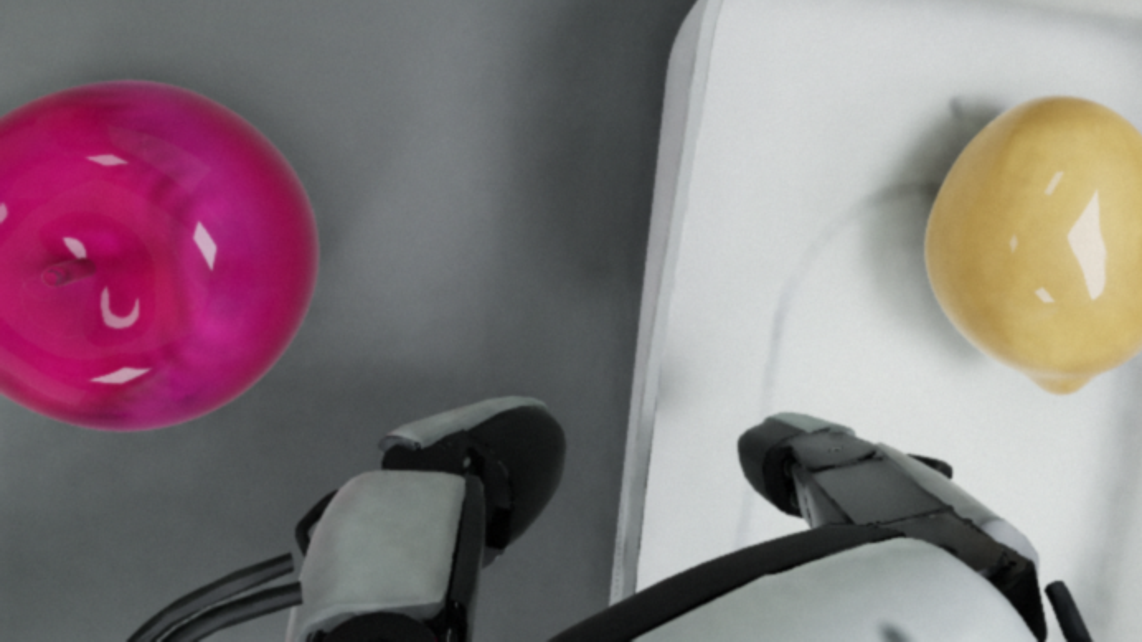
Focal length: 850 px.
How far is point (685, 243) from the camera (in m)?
0.26
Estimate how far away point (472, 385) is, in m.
0.26
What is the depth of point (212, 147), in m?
0.18
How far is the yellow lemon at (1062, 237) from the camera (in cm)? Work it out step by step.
Actual span ≈ 7.2 cm
Edges: (985, 354), (1136, 127)
Span in the image = √((1136 - 985)² + (354 - 127)²) = 273 px
Distance from the camera = focal length × actual span / span in the image = 850 × 7.2 / 273 = 22.4 cm
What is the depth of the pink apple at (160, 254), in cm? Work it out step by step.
Actual span ≈ 7.5 cm
Edges: (160, 82), (160, 429)
Span in the image = 429 - 82 = 347 px
Distance from the camera = focal length × actual span / span in the image = 850 × 7.5 / 347 = 18.4 cm
